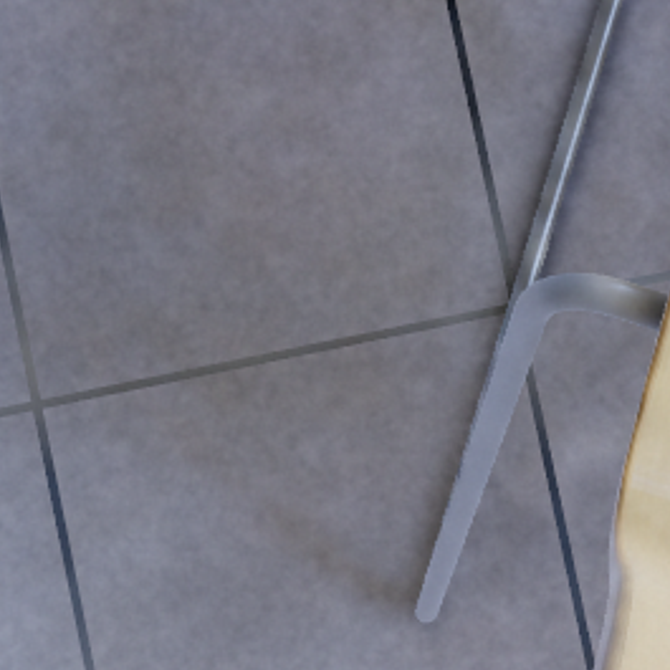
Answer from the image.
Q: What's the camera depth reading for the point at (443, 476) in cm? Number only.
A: 91.9
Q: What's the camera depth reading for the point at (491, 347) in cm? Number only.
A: 92.5
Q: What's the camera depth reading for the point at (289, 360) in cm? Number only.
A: 93.4
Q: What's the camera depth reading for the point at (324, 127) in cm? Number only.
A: 94.9
